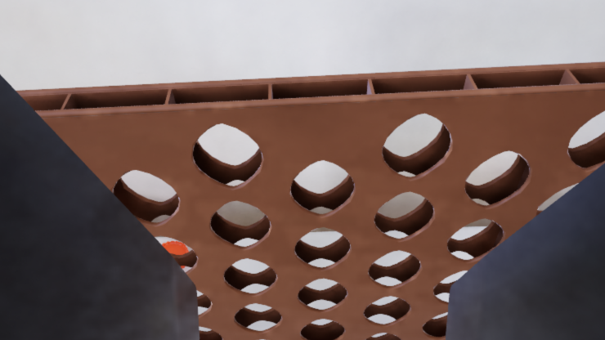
Given 30 cm, is the brown game rack near column 281, row 120 nearer the camera than that?
yes
closer one? the point at column 190, row 85 / the point at column 577, row 316
the point at column 577, row 316
What distance separates the point at column 89, row 199 from the camera?
4.4 cm
How far away from the viewer does the point at column 67, row 118 sit?
15.3 cm
In terms of distance to the camera, which is greater: the point at column 190, row 243 or the point at column 589, row 282?
the point at column 190, row 243
depth of the point at column 450, row 191
18.6 cm
What is the direct line distance between the point at column 450, row 191 and the brown game rack near column 281, row 120?
7.5 cm
